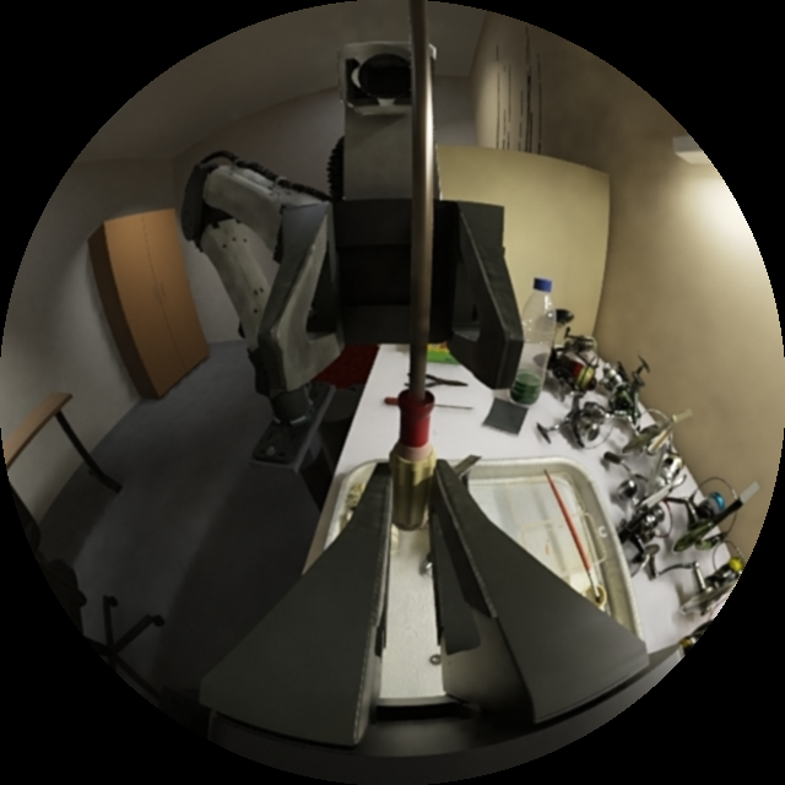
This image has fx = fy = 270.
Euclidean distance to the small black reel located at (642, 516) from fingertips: 300 mm.
